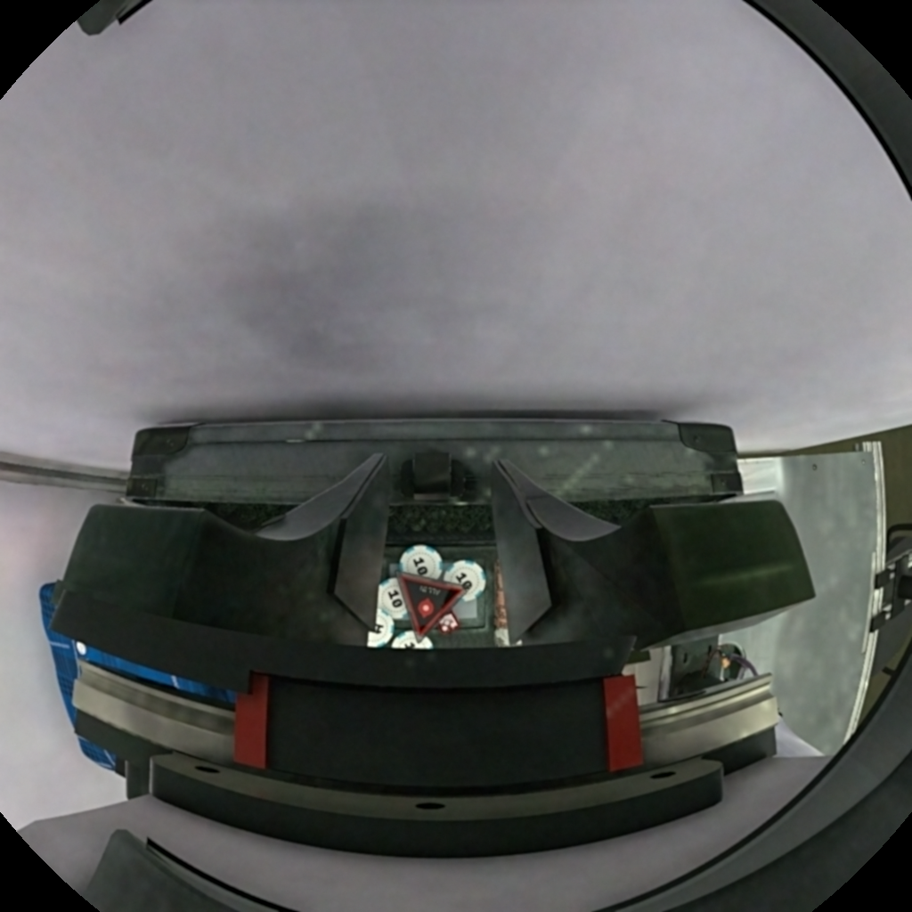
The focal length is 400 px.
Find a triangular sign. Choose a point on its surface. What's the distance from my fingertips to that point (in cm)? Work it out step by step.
Where the fingertips would meet: pixel (443, 452), depth ≈ 14.3 cm
Triangular sign: pixel (427, 591), depth ≈ 34.2 cm
Forward = object depth - fingertip depth = 34.2 - 14.3 = 19.9 cm
Right of the fingertips ≈ -2.1 cm
Down from the fingertips ≈ 12.3 cm
Total distance = √(forward² + right² + down²) = √(19.9² + (-2.1)² + 12.3²) = 23.5 cm
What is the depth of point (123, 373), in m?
0.109
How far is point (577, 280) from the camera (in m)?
0.082
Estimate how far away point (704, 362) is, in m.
0.132
